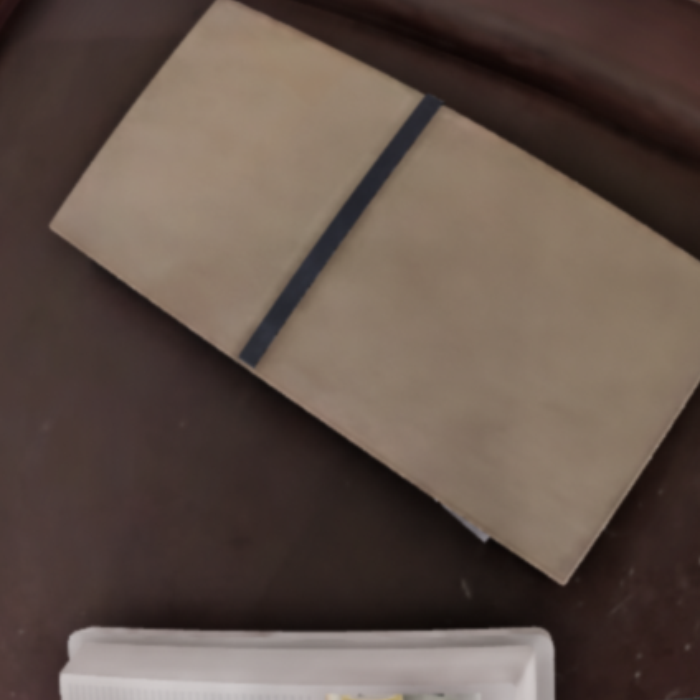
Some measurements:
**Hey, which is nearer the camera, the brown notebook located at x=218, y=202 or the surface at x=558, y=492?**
the surface at x=558, y=492

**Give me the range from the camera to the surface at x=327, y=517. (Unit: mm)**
200 millimetres

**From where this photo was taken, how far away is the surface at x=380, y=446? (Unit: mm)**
179 millimetres

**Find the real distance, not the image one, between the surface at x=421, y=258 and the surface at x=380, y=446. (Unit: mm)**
45 millimetres

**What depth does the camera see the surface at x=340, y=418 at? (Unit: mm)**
182 millimetres

